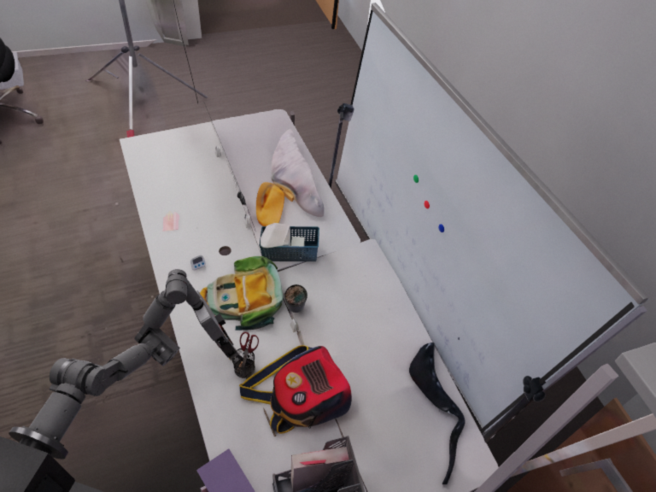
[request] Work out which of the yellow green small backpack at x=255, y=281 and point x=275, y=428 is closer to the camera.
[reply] Point x=275, y=428 sits closer.
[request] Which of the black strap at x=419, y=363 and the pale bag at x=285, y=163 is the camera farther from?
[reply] The farther one is the pale bag.
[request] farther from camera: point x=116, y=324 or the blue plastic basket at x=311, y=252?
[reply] My answer is point x=116, y=324.
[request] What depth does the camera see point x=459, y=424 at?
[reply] About 2.09 metres from the camera.
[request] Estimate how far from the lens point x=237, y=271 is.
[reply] 2.48 metres or so.
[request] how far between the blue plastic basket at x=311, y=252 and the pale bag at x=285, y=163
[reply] Roughly 0.61 metres in a straight line.
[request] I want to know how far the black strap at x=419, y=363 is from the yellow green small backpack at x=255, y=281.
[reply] Just about 0.81 metres.
